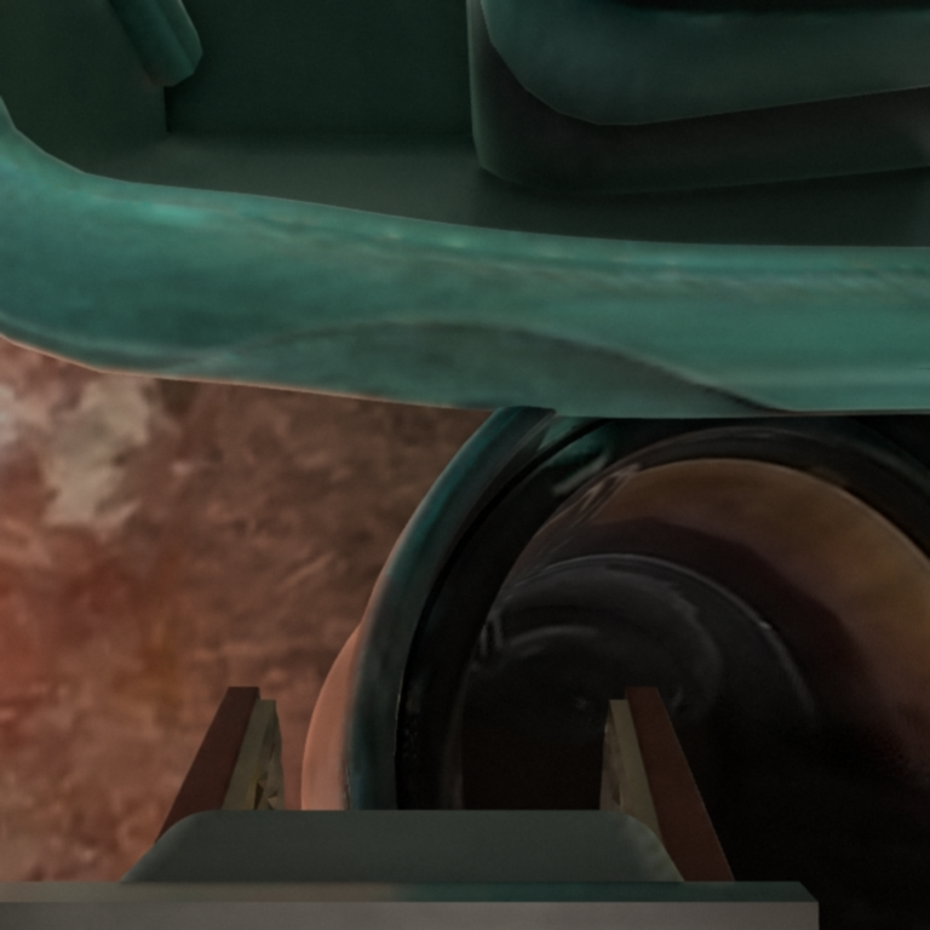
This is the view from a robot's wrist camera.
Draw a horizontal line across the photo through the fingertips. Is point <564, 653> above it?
Yes.
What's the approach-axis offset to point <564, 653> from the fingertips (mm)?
60 mm from the fingertips.
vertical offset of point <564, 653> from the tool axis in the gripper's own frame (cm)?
The gripper's vertical error to point <564, 653>, expressed in its own frame, is 1.9 cm down.
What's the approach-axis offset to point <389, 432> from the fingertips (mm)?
99 mm from the fingertips.
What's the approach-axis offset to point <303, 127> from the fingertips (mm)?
132 mm from the fingertips.
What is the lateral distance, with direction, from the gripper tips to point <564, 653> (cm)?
Around 2.0 cm right.
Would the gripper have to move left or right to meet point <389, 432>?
Left, no doubt.
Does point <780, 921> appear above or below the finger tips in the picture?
Point <780, 921> appears below the finger tips in the picture.
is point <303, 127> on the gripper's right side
no
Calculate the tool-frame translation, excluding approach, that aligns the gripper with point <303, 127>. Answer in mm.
Move the gripper 31 mm left and 62 mm up.
